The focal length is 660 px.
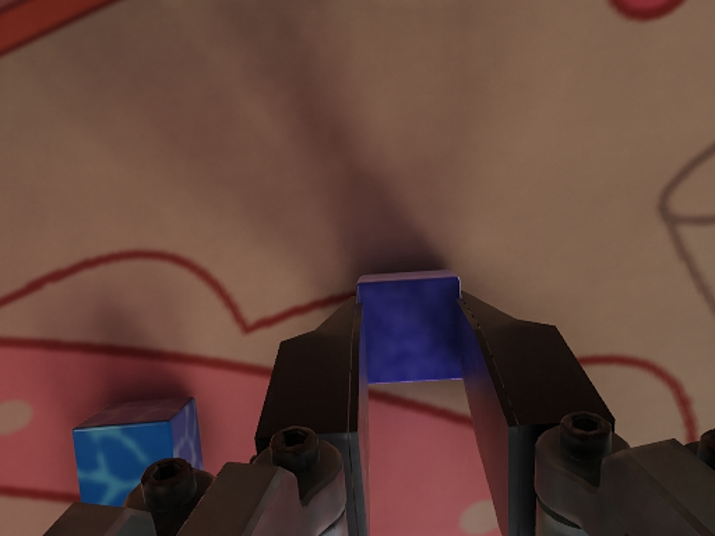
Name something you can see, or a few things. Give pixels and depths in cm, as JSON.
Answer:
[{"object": "blue block", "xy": [426, 341], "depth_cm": 12.5}]

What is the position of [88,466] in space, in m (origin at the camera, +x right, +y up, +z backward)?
(-0.053, -0.039, -0.129)

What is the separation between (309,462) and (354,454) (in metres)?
0.011

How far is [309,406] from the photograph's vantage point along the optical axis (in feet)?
0.275

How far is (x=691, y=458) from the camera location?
0.056 meters

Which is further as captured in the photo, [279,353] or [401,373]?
[401,373]

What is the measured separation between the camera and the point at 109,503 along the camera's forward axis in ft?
0.426

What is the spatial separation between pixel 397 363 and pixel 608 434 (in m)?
0.062

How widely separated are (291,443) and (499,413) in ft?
0.090

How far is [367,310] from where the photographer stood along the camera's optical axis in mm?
126

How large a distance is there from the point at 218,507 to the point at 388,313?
0.242 ft

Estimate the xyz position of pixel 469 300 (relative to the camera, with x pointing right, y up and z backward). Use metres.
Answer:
(0.021, -0.006, -0.122)

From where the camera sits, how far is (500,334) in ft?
0.326

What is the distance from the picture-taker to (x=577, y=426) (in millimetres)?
70

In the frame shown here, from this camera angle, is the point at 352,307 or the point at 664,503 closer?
the point at 664,503

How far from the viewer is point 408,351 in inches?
4.95

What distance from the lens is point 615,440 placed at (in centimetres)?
7.1
